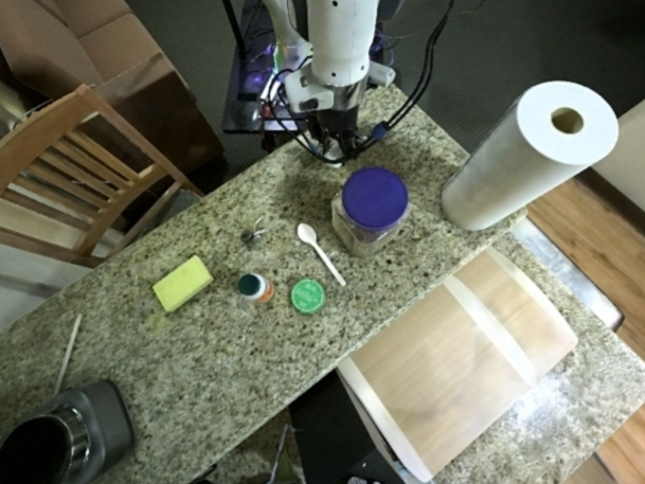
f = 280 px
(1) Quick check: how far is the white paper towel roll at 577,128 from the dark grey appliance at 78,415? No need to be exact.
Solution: 90 centimetres
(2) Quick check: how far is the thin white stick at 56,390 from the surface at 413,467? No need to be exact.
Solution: 76 centimetres
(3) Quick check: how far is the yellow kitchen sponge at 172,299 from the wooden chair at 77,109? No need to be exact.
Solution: 59 centimetres
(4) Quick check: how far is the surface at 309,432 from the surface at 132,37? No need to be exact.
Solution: 213 centimetres
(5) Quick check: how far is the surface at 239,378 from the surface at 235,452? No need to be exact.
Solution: 21 centimetres
